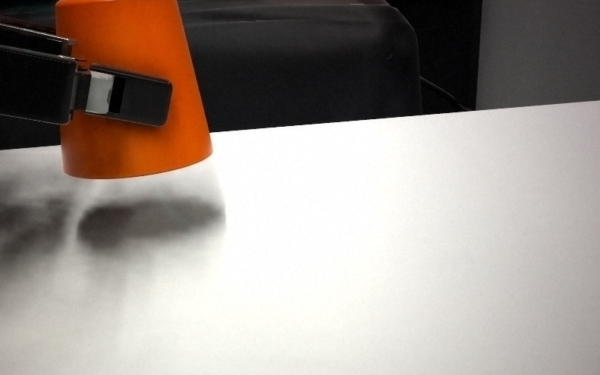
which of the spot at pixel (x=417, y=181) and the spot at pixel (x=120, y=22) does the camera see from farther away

The spot at pixel (x=417, y=181)

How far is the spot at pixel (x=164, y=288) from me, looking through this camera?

Around 38 cm

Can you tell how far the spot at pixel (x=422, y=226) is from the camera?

Around 43 cm

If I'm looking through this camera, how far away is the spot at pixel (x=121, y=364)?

Around 33 cm

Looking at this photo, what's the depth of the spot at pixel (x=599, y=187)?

Around 47 cm

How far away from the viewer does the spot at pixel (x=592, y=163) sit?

Around 50 cm

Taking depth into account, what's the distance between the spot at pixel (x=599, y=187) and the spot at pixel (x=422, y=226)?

Around 11 cm

